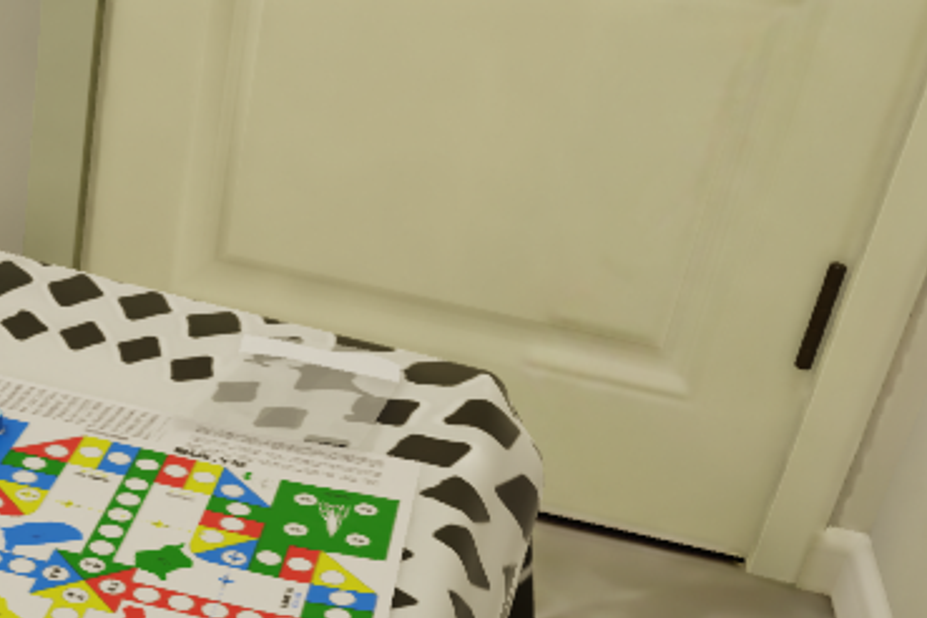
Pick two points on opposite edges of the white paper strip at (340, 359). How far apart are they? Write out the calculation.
Real size ~ 8.3 cm
Edges: (241, 340), (399, 371)
Size in the image = sqrt((399 - 241)**2 + (371 - 340)**2) = 161 px
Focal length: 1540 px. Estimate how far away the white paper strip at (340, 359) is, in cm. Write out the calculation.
Distance = focal length * real size / size in the image = 1540 * 8.3 / 161 = 79.4 cm
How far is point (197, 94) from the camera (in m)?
1.607
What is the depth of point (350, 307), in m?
1.695
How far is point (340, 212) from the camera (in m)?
1.639
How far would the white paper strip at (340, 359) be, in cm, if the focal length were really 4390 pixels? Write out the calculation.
Distance = focal length * real size / size in the image = 4390 * 8.3 / 161 = 226.3 cm
